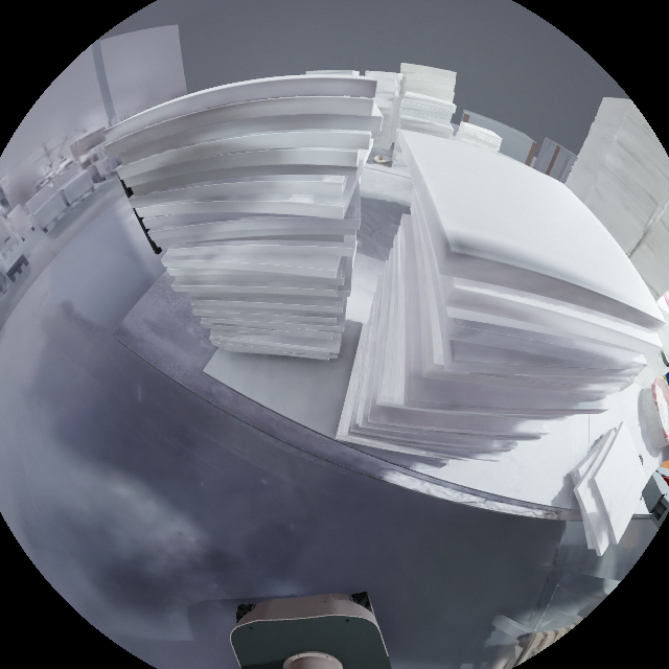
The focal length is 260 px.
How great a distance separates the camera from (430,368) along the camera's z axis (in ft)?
0.345

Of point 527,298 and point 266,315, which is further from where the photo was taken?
point 266,315

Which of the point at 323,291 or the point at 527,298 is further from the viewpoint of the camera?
the point at 323,291

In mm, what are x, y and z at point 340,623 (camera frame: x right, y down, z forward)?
(17, 877, 438)

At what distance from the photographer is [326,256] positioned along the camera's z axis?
18.1 cm

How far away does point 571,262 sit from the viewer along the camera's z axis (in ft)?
0.217

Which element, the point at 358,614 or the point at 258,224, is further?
the point at 358,614

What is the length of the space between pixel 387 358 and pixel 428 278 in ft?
0.184

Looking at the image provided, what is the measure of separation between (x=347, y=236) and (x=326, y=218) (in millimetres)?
35

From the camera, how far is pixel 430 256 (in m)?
0.125

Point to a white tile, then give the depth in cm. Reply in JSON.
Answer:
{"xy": [268, 301], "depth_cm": 22.9}

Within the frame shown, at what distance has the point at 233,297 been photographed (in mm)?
231

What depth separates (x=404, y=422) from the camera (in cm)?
15.5

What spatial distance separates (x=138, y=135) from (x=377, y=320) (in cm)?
21.2

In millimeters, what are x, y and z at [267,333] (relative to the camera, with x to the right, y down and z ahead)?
(-75, -1, 283)

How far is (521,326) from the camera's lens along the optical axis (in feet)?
0.267

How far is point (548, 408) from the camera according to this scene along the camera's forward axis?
4.02 inches

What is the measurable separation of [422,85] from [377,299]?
1.027m
